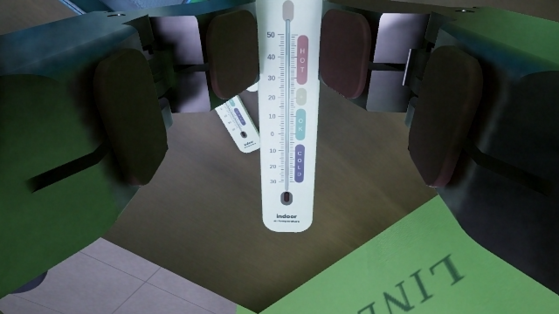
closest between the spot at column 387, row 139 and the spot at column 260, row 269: spot at column 387, row 139
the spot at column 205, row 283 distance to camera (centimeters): 53.2
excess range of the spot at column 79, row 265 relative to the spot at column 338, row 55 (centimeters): 149.0
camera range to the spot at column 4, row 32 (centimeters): 31.1
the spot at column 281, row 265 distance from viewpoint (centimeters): 50.9
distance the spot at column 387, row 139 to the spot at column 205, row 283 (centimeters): 39.4
